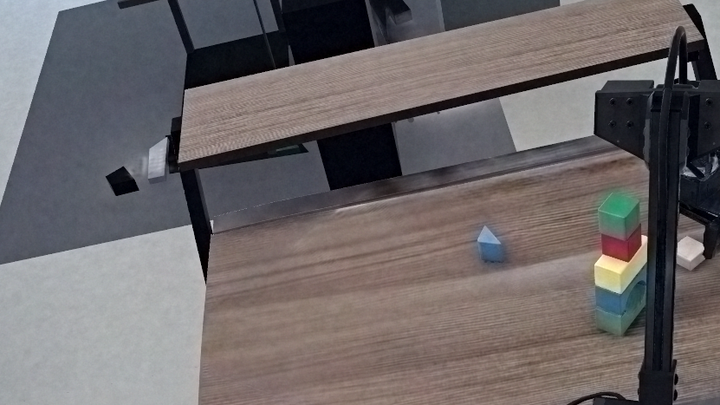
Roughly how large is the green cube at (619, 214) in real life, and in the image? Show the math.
True size: about 4.1 cm
Edge pixels: (613, 236), (625, 196)
Size in the image = sqrt((625 - 613)^2 + (236 - 196)^2) = 42 px
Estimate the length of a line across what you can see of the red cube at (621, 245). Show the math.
True size: about 3.9 cm
Edge pixels: (602, 251), (641, 240)
Size in the image = sqrt((641 - 602)^2 + (251 - 240)^2) = 41 px
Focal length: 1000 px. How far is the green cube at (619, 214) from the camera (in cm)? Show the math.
Distance from the camera = focal length * true size / size in the image = 1000 * 4.1 / 42 = 97.6 cm
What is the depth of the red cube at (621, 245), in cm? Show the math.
Distance from the camera = focal length * true size / size in the image = 1000 * 3.9 / 41 = 95.1 cm
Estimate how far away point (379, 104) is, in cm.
120.3
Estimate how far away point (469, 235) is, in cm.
120.1
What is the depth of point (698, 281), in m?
1.07
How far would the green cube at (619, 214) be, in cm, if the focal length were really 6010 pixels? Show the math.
Distance from the camera = focal length * true size / size in the image = 6010 * 4.1 / 42 = 586.7 cm
